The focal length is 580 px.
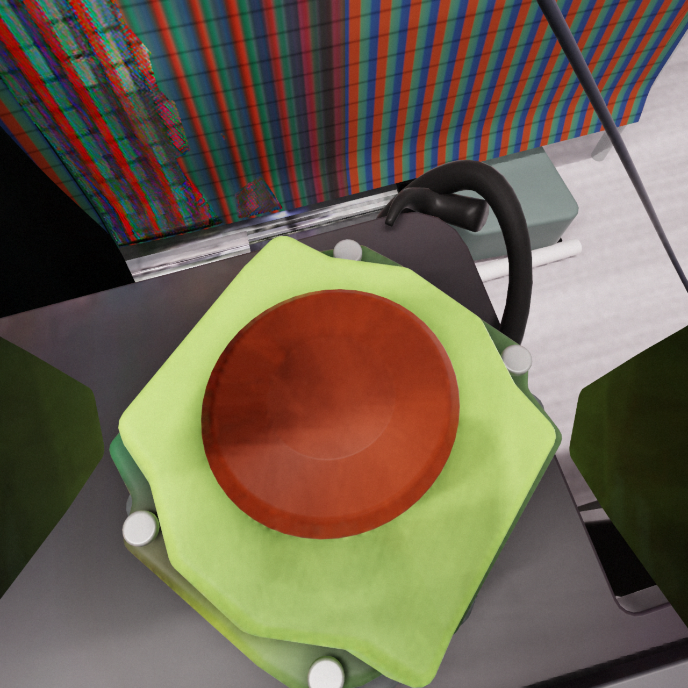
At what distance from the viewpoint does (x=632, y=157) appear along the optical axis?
122.8 centimetres

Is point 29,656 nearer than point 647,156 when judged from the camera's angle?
Yes

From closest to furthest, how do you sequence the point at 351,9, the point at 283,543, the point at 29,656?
the point at 283,543
the point at 29,656
the point at 351,9

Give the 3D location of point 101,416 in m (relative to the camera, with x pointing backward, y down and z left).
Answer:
(-0.181, 0.023, 0.076)

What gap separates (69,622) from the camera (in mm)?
161

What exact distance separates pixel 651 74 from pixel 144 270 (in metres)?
0.94

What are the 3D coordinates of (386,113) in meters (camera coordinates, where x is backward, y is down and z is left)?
(-0.865, -0.345, -0.063)

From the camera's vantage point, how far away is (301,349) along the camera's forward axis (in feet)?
0.30

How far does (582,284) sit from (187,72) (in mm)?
810

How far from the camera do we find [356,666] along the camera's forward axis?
113mm

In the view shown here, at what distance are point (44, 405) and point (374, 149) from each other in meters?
0.92

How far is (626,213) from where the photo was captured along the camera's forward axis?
46.50 inches

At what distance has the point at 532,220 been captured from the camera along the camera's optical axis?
1022mm

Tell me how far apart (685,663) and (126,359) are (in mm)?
179

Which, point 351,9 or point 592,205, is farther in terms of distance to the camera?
point 592,205

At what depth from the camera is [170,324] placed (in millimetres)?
191

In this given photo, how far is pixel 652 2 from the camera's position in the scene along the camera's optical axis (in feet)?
2.68
